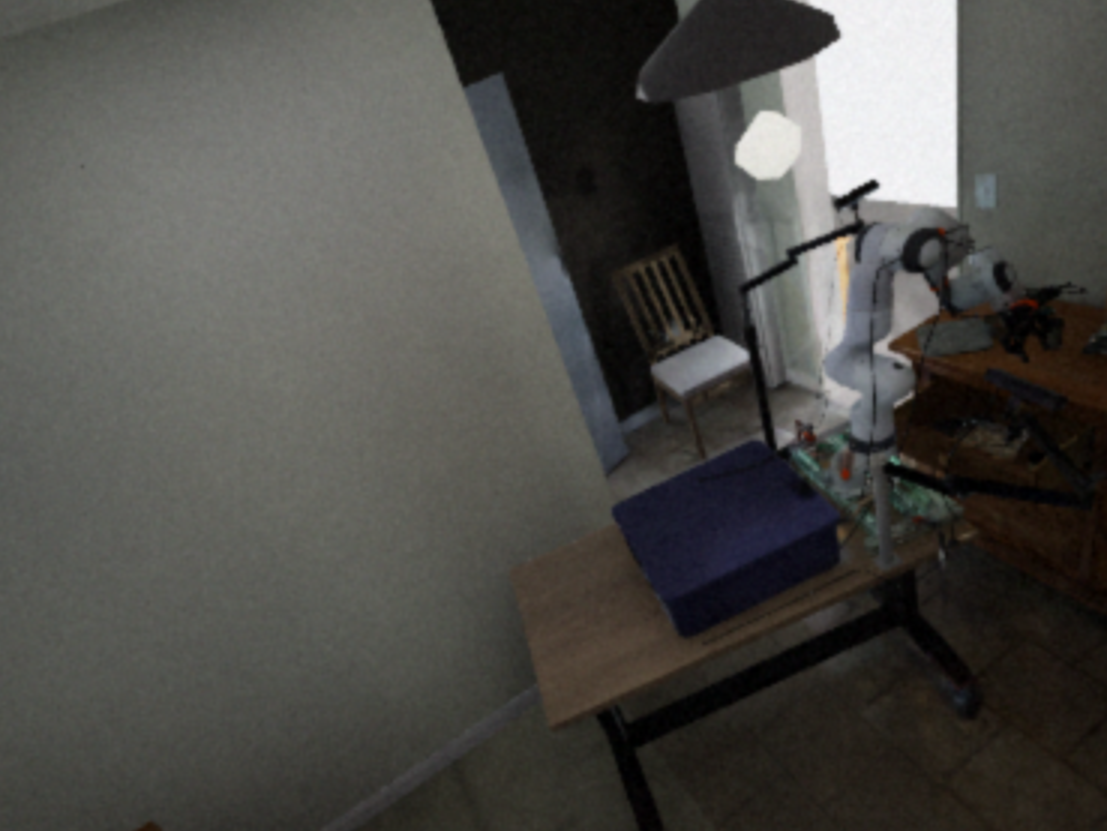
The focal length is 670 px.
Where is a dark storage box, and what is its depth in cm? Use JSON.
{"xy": [754, 538], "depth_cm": 171.7}
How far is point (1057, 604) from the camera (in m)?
2.335
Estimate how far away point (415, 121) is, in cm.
169.6
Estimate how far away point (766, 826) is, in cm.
204.0
